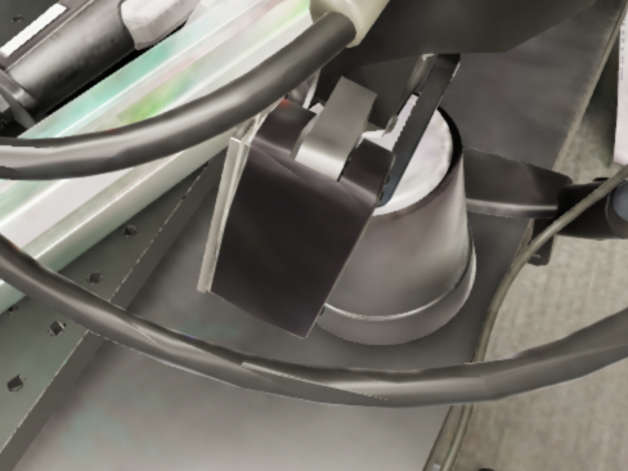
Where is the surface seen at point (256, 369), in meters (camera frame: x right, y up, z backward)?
(-0.009, -0.021, -0.116)

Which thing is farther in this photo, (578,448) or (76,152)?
(578,448)

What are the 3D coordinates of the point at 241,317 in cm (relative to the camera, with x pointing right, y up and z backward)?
(-2.9, -3.3, -29.9)

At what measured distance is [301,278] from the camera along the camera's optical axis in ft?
0.538

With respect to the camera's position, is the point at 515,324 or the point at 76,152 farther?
the point at 515,324

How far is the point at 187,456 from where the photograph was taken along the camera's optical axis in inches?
10.53

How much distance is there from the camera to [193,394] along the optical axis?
0.281 meters

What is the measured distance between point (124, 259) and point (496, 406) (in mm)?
867

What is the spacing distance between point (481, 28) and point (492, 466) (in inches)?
38.21

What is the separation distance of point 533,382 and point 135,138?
0.060m

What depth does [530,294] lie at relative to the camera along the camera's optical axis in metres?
1.169

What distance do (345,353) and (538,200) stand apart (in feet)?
0.332

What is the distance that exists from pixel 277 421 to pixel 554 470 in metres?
0.847

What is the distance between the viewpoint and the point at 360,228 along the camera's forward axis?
14.5cm

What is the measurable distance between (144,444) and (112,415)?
19mm

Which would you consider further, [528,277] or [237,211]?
[528,277]

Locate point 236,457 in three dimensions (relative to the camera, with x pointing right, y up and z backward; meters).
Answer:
(-0.028, -0.079, -0.264)

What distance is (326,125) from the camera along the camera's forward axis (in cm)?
14.9

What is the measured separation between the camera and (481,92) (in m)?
0.354

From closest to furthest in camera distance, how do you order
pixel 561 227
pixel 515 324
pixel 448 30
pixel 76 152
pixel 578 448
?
pixel 76 152
pixel 448 30
pixel 561 227
pixel 578 448
pixel 515 324

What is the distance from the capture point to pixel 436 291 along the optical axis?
269 millimetres

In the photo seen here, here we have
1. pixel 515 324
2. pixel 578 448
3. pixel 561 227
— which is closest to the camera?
pixel 561 227

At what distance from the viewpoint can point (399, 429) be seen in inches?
10.32
